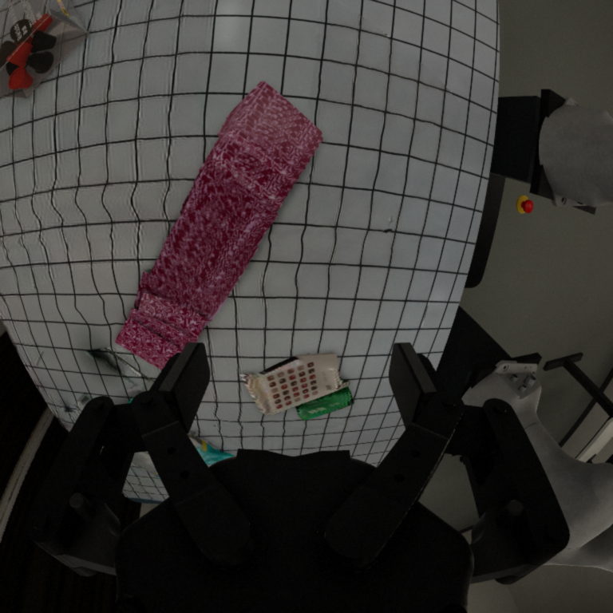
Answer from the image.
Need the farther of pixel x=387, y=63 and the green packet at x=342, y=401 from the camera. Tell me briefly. The more distant is the green packet at x=342, y=401.
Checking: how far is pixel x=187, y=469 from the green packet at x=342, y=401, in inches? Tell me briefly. Around 17.9 inches.
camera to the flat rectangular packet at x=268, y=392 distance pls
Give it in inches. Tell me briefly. That's 17.7 inches.
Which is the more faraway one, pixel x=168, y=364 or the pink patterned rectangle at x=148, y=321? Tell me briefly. The pink patterned rectangle at x=148, y=321 is deeper.
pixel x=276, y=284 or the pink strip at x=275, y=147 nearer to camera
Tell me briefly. The pink strip at x=275, y=147, I think.
